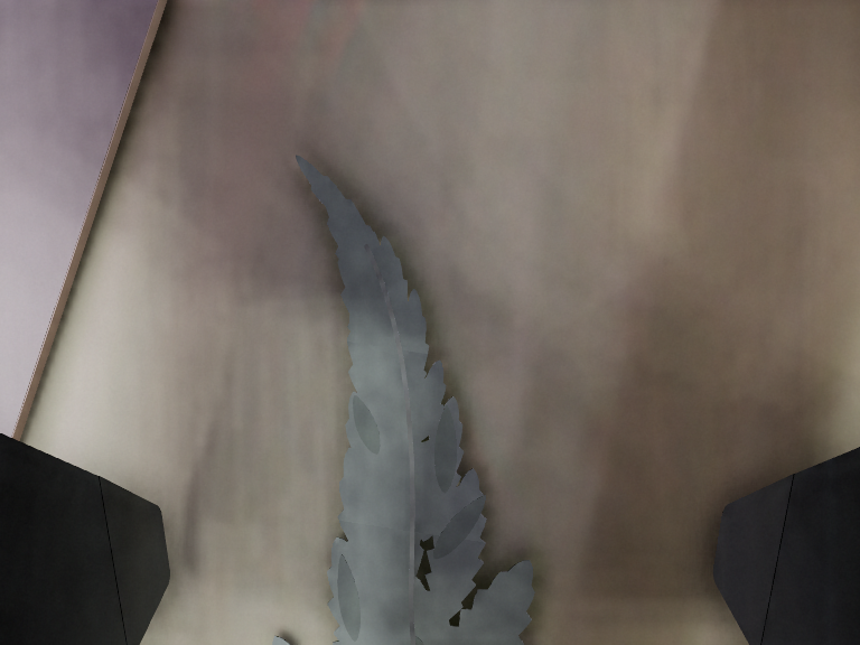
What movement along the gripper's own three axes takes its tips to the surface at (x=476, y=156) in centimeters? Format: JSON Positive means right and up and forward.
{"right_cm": 0.6, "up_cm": 4.1, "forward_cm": 2.7}

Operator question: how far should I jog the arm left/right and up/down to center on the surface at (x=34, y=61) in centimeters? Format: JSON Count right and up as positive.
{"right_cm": -5.8, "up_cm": 5.4}

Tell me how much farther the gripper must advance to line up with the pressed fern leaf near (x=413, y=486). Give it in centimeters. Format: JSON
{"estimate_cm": 0.8}

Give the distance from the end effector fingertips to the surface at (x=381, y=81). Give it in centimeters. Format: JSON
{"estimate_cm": 6.0}

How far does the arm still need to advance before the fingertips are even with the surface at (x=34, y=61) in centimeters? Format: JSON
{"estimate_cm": 2.6}

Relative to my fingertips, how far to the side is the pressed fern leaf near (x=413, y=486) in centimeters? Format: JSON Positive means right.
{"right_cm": -0.4}

